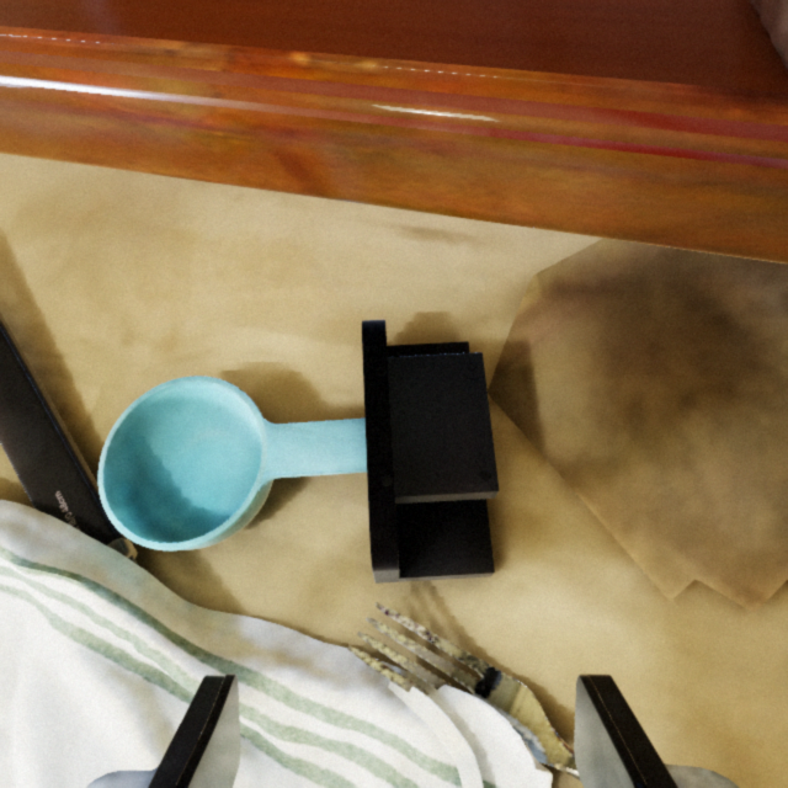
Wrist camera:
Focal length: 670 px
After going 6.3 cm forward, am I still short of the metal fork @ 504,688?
Yes
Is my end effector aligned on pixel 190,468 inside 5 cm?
No
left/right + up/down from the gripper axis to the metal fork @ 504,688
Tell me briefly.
Shift 3.7 cm to the right and 5.2 cm down.
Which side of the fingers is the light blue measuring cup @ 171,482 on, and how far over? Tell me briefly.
Around 10.1 cm to the left.
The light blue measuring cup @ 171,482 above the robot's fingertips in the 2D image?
Yes.
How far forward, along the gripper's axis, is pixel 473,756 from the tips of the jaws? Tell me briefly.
Approximately 7.0 cm.
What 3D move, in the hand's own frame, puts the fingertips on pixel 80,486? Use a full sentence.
Shift 13.9 cm to the left, 1.0 cm up and 14.0 cm forward.
